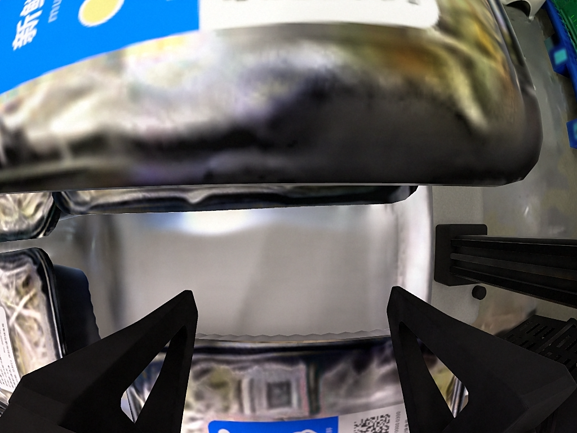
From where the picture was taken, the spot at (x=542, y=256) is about 0.35m away.
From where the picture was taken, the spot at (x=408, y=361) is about 0.09m away.
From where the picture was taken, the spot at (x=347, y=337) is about 0.16m away.
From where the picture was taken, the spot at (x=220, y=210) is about 0.12m away.
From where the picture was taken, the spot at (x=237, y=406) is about 0.11m away.
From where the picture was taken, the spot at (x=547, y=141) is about 0.95m away.
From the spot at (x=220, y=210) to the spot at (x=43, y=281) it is 0.12m.
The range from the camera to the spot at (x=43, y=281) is 0.13m.
